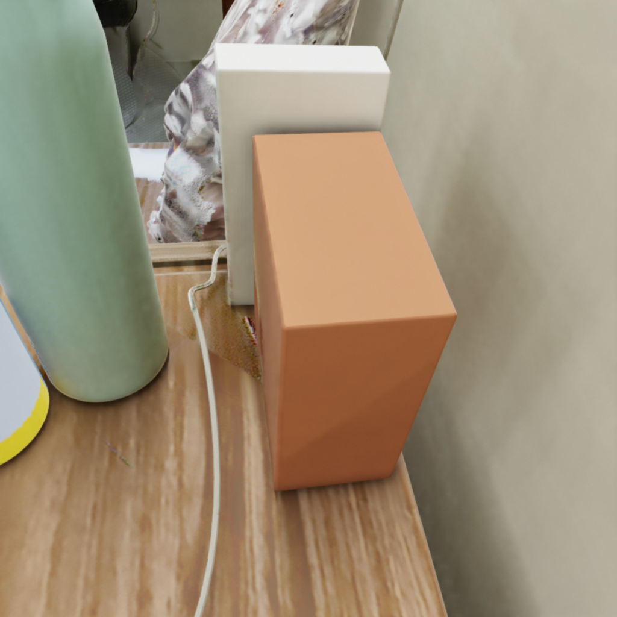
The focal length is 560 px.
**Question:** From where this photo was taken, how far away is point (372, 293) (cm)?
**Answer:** 16.2

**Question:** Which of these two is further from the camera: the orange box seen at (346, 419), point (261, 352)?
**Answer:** point (261, 352)

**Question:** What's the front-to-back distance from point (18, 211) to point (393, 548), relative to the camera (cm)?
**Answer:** 5.3

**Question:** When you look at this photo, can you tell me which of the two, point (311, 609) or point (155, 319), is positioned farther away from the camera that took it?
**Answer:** point (155, 319)

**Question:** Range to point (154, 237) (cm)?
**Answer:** 48.3

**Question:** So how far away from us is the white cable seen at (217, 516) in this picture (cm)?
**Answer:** 21.4

